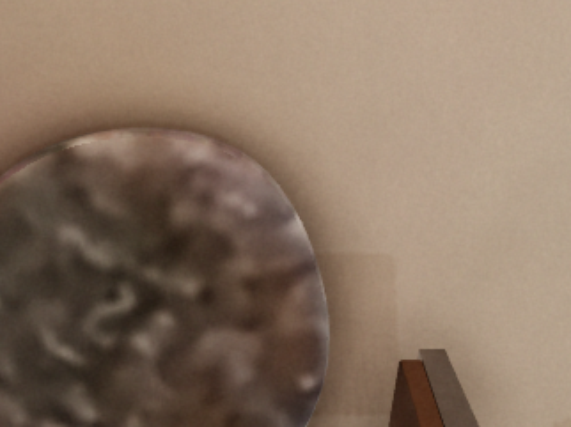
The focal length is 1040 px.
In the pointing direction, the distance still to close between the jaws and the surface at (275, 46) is 37 mm.
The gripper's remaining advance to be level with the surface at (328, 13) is 39 mm.
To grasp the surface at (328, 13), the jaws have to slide right.
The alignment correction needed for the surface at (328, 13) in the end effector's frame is 30 mm to the right and 44 mm up.
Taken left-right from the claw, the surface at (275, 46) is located 21 mm to the right.
